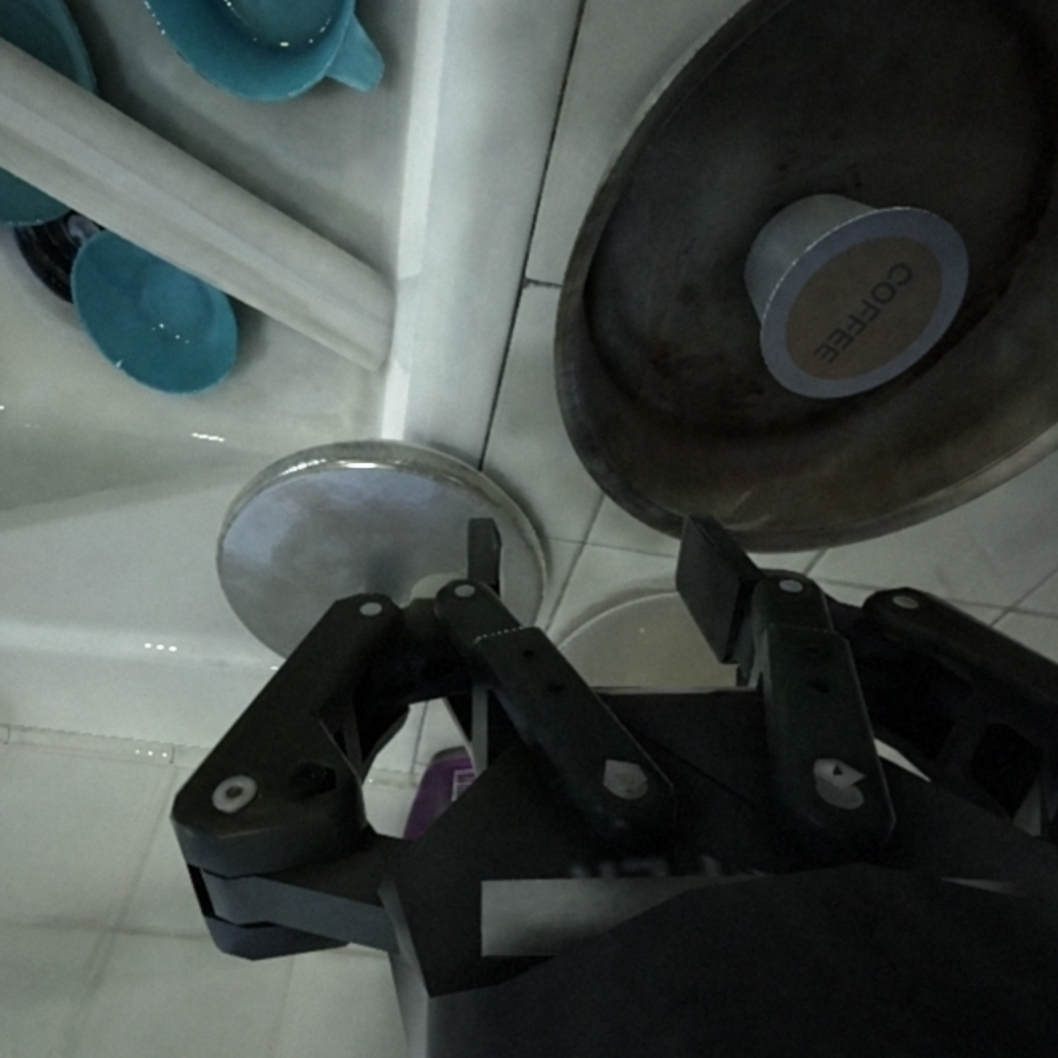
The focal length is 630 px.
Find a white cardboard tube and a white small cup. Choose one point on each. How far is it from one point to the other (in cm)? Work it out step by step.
White cardboard tube: pixel (76, 163), depth ≈ 29.8 cm
White small cup: pixel (841, 309), depth ≈ 17.2 cm
Offset in the image plane ≈ 30.9 cm
Depth offset = 29.8 - 17.2 = 12.6 cm
Distance = √(offset in the image plane² + depth offset²) = √(30.9² + 12.6²) = 33.4 cm
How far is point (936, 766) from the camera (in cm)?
11.2
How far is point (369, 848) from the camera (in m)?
0.08
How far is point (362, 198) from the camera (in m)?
0.36
